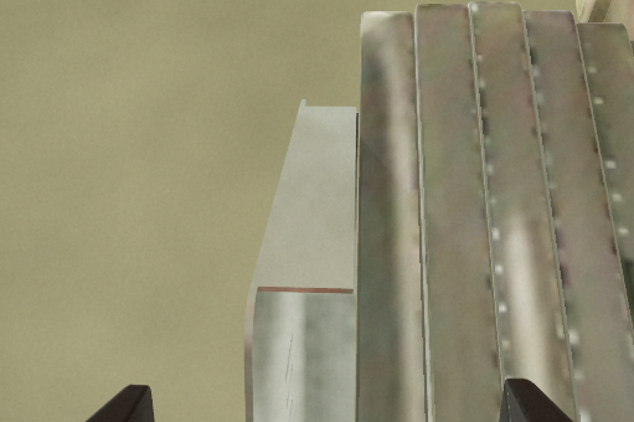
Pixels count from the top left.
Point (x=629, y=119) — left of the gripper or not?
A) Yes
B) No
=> B) No
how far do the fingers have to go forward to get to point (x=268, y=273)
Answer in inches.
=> 0.4 inches
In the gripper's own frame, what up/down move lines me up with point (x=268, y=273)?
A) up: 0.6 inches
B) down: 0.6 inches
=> A) up: 0.6 inches
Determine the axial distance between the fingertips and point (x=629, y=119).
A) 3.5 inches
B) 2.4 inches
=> A) 3.5 inches
